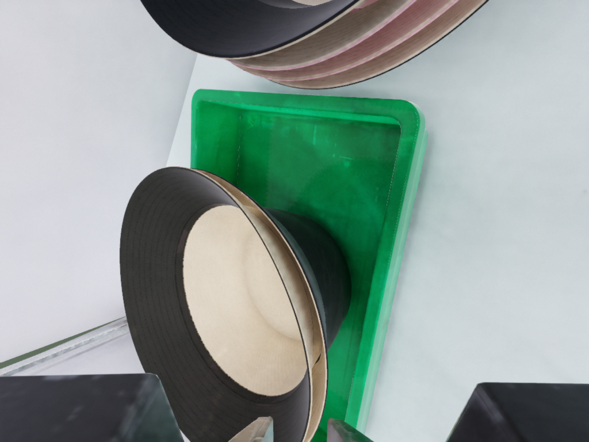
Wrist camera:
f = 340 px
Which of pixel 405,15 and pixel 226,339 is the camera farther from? Pixel 226,339.
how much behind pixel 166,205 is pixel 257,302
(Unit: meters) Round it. About 0.09 m.
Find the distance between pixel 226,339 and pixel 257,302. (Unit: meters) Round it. About 0.06 m.
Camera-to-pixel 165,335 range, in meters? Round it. About 0.36 m.
